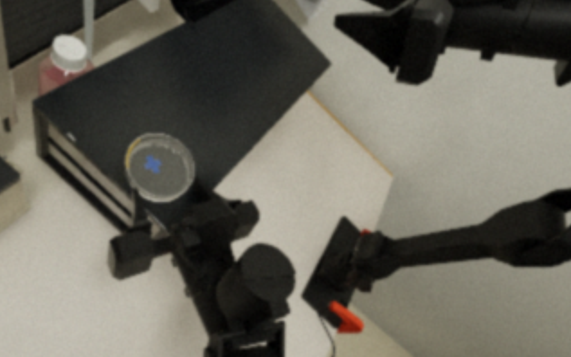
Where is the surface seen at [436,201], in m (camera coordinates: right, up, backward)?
(0.439, -0.073, -1.062)

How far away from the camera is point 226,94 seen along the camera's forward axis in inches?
22.50

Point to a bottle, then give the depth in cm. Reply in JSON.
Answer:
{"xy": [62, 60], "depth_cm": 40.8}

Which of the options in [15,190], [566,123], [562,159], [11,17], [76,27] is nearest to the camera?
[15,190]

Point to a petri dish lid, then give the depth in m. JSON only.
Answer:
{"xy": [175, 173], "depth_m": 0.436}

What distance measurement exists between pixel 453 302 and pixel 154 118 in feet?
4.46

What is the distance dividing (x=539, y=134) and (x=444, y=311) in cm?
90.2

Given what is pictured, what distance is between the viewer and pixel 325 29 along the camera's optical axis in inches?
32.83

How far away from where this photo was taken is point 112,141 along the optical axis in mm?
423

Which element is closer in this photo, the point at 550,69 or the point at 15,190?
the point at 15,190

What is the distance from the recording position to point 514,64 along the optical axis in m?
0.74

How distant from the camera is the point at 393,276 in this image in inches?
55.88

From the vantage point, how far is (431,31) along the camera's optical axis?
272 mm

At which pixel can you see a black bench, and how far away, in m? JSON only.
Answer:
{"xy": [258, 45], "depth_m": 0.669}

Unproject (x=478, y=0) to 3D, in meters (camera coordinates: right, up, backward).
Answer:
(0.156, 0.148, -0.304)

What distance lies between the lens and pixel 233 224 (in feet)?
1.16

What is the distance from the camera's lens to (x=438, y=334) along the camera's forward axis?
1586 millimetres

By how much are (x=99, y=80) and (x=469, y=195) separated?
0.97m

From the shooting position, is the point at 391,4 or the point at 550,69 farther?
the point at 550,69

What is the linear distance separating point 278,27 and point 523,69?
0.51 metres
